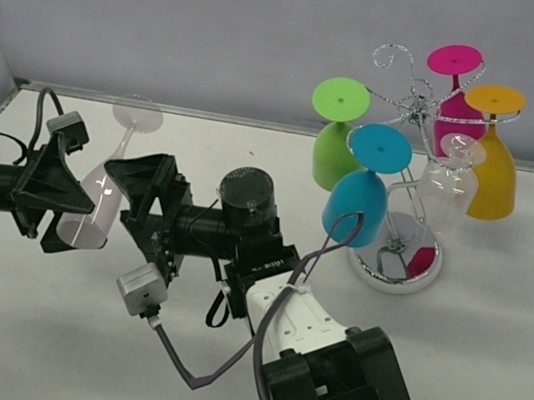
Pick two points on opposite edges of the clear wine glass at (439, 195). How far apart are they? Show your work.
Actual size ≈ 6.7 cm
Edge pixels: (416, 187), (468, 207)
Size in pixels = √((468 − 416)² + (207 − 187)²) = 56 px
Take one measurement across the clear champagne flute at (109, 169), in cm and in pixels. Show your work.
Actual size ≈ 21.8 cm
Edge pixels: (72, 246), (145, 97)
Size in pixels = √((145 − 72)² + (246 − 97)²) = 166 px
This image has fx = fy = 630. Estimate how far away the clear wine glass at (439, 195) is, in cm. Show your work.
Depth = focal length × actual size / size in pixels = 630 × 6.7 / 56 = 75.4 cm
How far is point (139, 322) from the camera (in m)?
0.944
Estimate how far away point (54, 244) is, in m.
0.740
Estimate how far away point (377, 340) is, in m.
0.445
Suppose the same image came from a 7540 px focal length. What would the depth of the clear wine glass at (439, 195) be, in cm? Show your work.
Depth = focal length × actual size / size in pixels = 7540 × 6.7 / 56 = 902.1 cm
